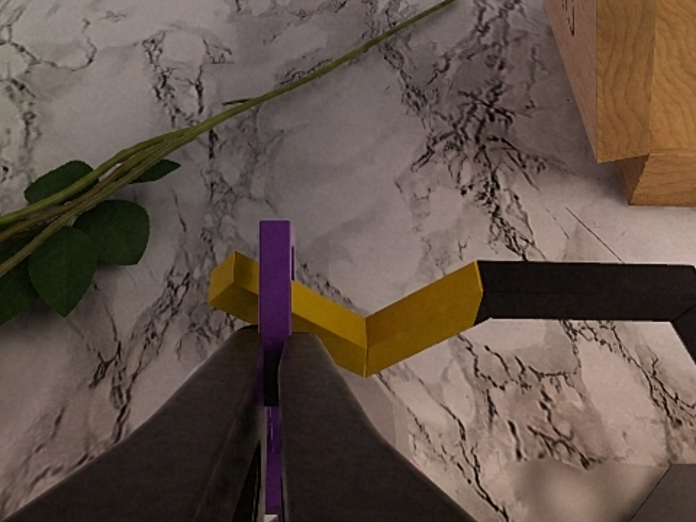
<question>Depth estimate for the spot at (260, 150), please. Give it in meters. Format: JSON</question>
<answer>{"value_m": 0.438}</answer>
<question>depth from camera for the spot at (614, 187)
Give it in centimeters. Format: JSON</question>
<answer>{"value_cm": 42.7}</answer>
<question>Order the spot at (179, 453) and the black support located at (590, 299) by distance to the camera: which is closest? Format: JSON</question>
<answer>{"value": "spot at (179, 453)"}</answer>
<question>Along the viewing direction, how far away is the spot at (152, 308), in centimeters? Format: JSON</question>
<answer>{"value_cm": 36.1}</answer>
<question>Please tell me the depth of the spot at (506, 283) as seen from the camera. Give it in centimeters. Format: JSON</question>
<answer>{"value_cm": 11.0}</answer>
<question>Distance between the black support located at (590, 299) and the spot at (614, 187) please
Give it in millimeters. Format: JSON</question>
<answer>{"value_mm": 336}</answer>
